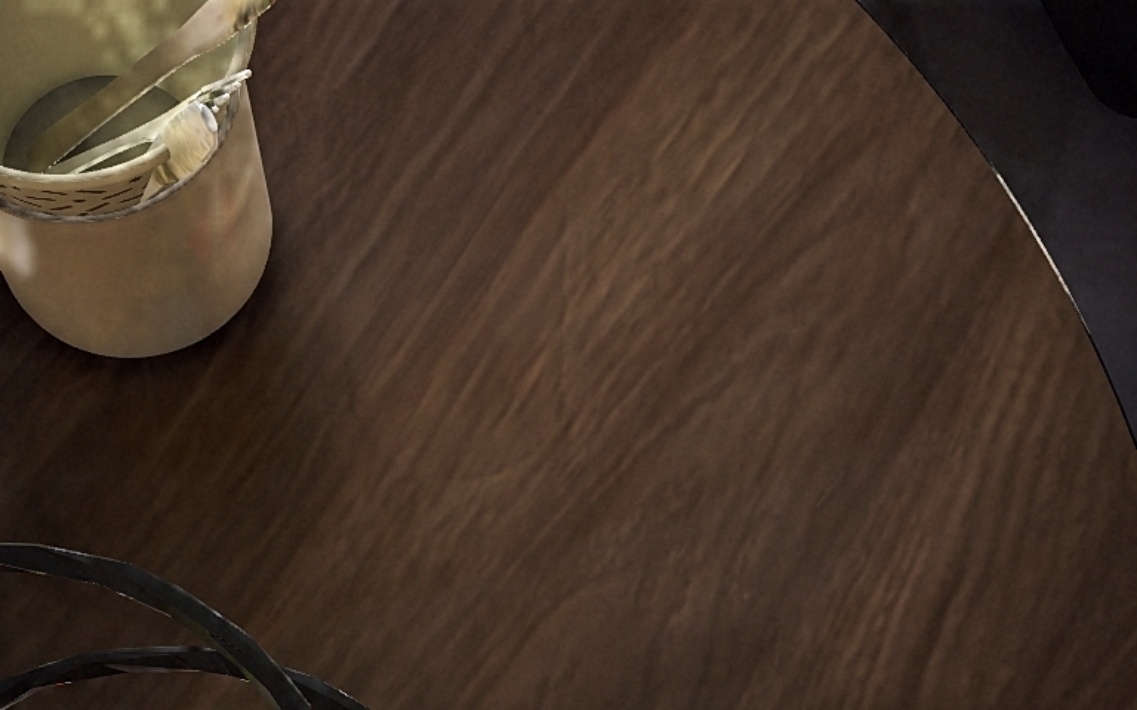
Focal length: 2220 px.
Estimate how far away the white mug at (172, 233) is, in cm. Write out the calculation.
Actual span: about 7.6 cm
Opposite edges: (22, 307), (266, 188)
Span in pixels = sqrt((266 - 22)^2 + (307 - 188)^2) = 271 px
Depth = focal length * actual span / span in pixels = 2220 * 7.6 / 271 = 62.3 cm
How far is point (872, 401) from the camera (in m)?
0.645
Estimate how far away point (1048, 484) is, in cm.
63.9
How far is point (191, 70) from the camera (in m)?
0.601
